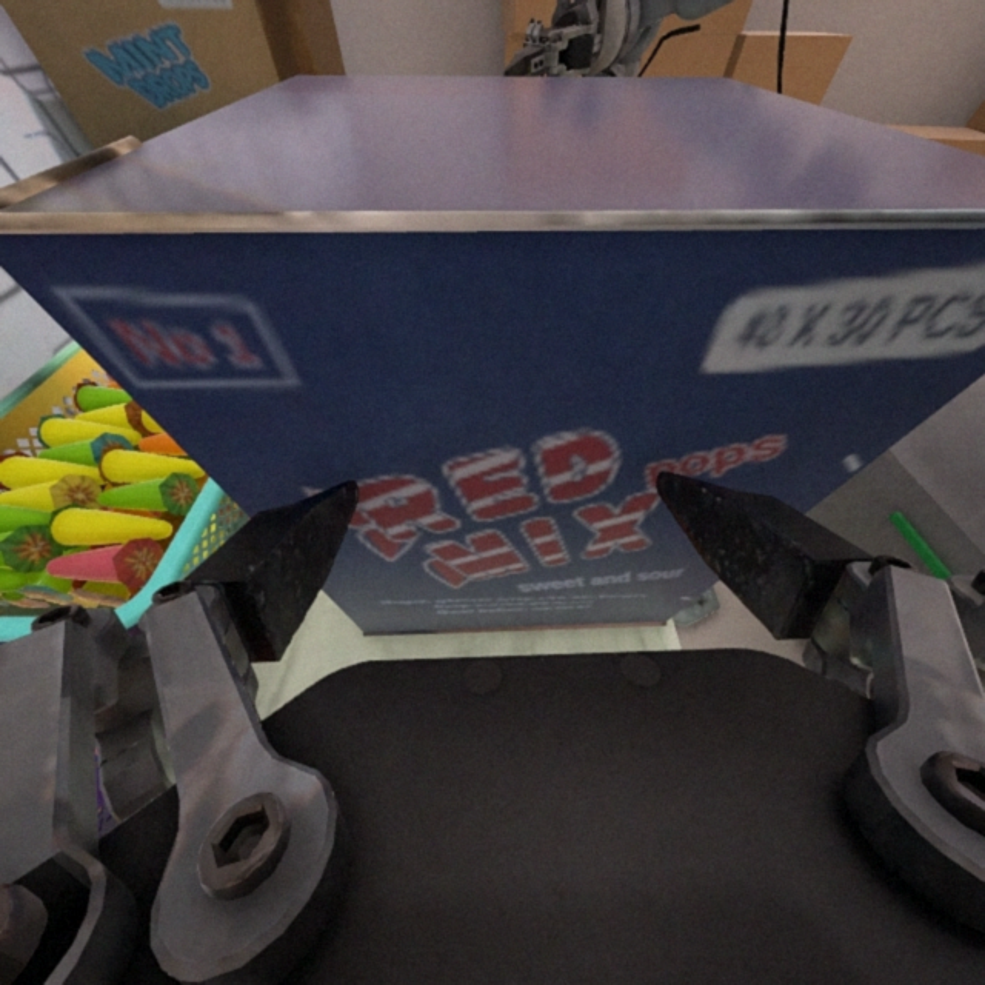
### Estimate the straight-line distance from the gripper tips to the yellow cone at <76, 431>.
Approx. 415 millimeters

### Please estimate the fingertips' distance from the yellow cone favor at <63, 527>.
Approx. 334 millimeters

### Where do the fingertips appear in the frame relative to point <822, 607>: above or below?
Above

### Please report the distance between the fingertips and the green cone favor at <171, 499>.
Approx. 290 millimeters

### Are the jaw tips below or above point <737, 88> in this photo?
Below

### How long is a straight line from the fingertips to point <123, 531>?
Approx. 305 millimeters

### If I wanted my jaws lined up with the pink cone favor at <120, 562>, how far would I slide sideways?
Left 247 millimeters

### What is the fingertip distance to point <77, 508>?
Approx. 343 millimeters

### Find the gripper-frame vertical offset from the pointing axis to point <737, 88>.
Up 152 millimeters

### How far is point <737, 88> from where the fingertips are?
Approx. 228 millimeters

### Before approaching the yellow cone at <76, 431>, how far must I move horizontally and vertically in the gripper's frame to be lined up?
Left 362 millimeters / down 39 millimeters

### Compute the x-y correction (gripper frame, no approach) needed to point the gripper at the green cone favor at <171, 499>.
Left 246 millimeters / down 75 millimeters

